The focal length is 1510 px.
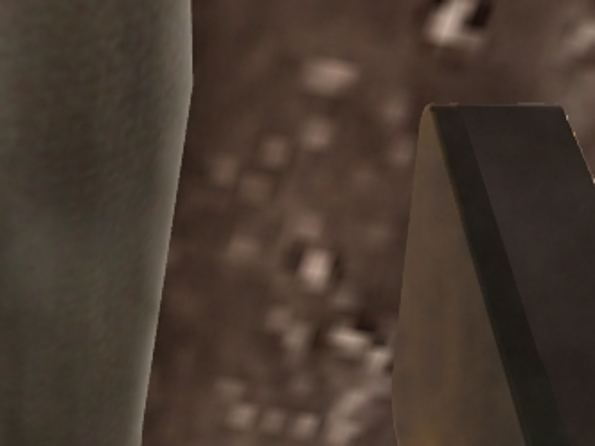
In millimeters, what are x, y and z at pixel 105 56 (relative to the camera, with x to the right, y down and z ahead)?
(-11, -9, 83)

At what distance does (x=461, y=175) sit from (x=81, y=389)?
37 mm

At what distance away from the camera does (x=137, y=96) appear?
0.282 ft

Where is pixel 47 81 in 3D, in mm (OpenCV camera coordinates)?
(-14, -8, 81)

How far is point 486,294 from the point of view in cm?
6.3

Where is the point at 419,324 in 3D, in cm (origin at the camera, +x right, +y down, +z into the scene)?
(0.6, 0.5, 7.8)

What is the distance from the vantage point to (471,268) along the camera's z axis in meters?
0.065

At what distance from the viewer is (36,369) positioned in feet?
0.308

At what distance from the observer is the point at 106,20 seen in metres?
0.082

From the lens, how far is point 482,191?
0.069 meters

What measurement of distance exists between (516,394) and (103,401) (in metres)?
0.047

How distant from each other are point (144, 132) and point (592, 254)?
0.032 metres

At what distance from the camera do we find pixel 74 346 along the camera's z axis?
9.4 centimetres

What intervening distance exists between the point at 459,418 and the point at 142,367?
39mm

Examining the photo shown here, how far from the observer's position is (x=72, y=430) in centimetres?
9.9

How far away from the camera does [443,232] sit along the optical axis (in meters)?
0.071

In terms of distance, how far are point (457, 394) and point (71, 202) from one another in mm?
28

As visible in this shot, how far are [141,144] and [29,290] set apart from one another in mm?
11
